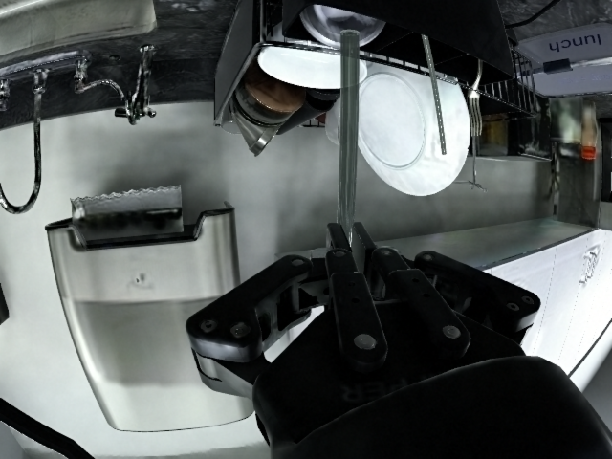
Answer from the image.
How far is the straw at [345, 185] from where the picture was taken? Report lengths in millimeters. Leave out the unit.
155

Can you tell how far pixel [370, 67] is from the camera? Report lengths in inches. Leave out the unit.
14.8

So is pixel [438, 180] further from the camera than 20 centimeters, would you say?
Yes

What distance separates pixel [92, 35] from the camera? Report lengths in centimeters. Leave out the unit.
36.1

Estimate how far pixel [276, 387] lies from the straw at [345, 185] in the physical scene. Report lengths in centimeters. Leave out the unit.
11.2

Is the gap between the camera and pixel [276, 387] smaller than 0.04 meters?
No

